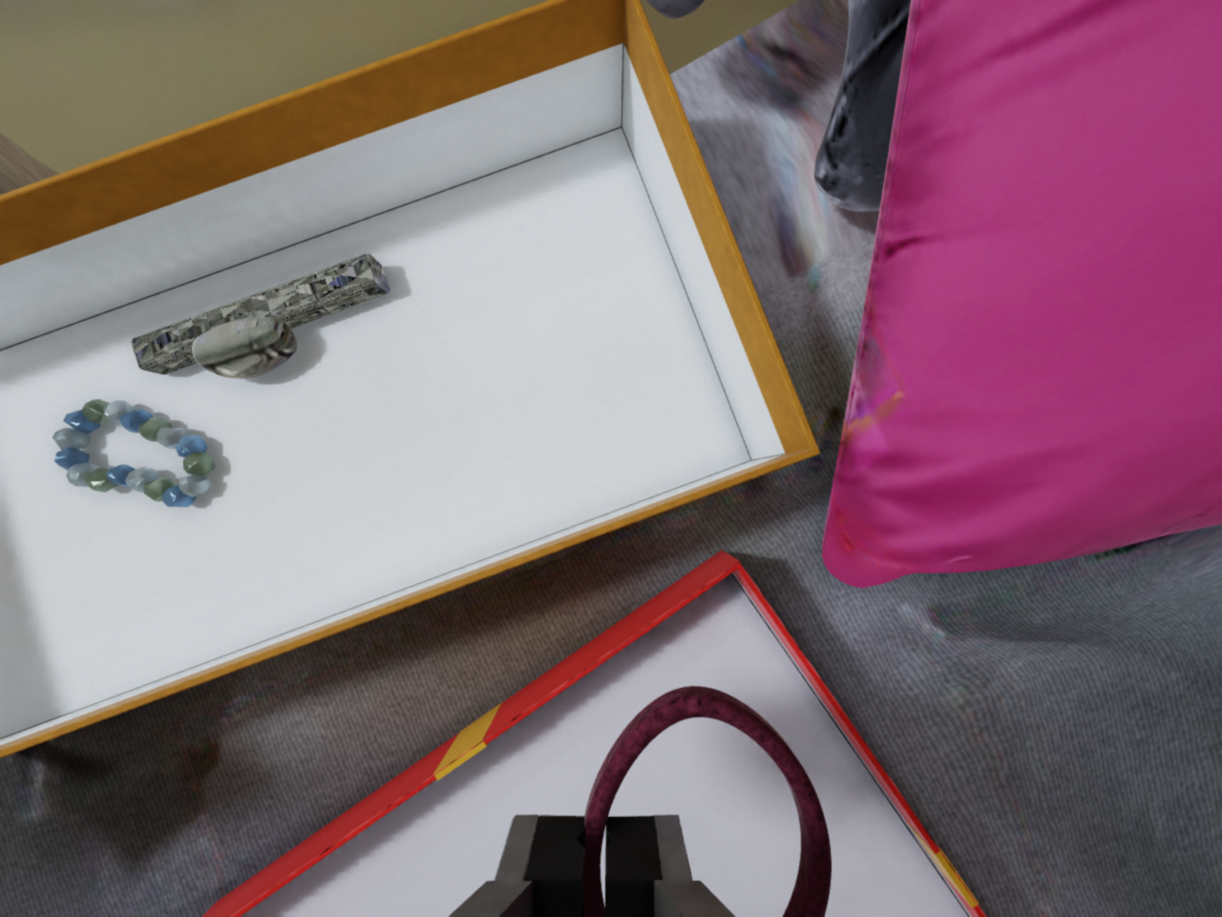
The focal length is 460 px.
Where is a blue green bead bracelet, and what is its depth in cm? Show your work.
Position in the image: (192, 459)
Edge pixels: (54, 433), (214, 468)
Size in pixels = √((214 − 54)² + (468 − 433)²) = 164 px
Actual size ≈ 6.8 cm
Depth = focal length × actual size ÷ size in pixels = 460 × 6.8 ÷ 164 = 19.1 cm
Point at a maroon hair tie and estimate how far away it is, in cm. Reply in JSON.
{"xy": [811, 898], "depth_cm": 8.6}
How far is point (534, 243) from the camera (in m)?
0.212
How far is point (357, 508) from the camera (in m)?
0.206
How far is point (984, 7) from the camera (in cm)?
10.6
